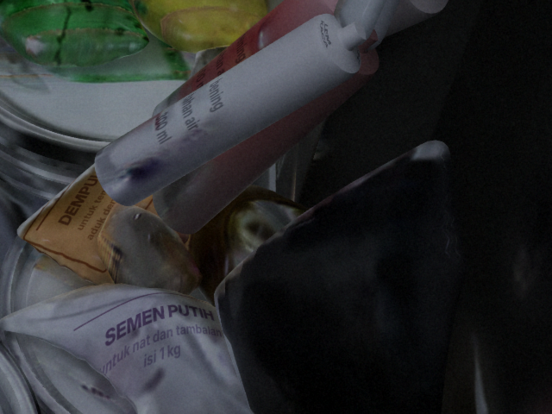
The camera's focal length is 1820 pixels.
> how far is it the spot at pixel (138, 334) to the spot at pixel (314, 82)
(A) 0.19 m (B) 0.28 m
(B) 0.28 m
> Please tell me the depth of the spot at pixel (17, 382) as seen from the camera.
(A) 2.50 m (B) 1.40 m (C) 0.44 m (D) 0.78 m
(B) 1.40 m
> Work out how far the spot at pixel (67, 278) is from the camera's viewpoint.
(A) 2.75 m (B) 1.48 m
(B) 1.48 m
